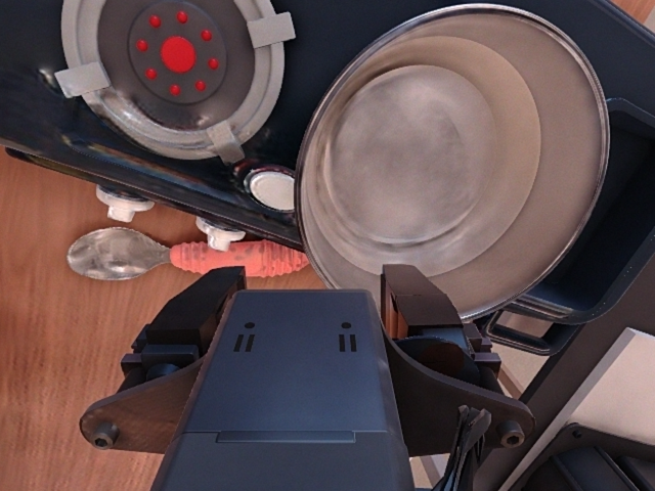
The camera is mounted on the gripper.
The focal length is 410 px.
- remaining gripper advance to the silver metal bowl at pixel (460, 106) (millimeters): 60
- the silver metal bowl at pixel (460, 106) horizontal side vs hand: right
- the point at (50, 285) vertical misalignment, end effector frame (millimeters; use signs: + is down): 42
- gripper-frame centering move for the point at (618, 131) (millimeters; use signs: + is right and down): [177, -39]
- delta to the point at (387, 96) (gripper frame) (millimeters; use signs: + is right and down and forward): [31, -63, 54]
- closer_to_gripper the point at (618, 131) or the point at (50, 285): point at (50, 285)
